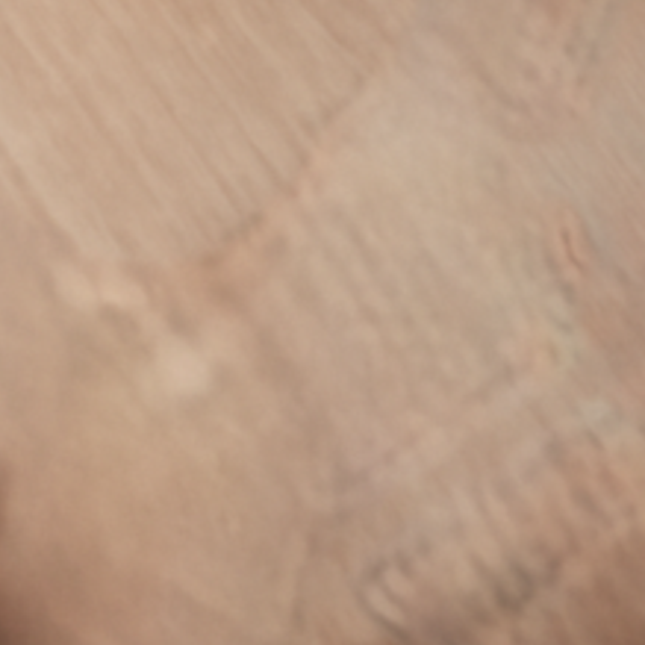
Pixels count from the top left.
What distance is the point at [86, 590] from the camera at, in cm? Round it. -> roughly 15 centimeters
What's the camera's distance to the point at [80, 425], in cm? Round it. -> roughly 15 centimeters
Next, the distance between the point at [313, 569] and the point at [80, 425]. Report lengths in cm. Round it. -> roughly 5 centimeters
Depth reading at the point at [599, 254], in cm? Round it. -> roughly 17 centimeters
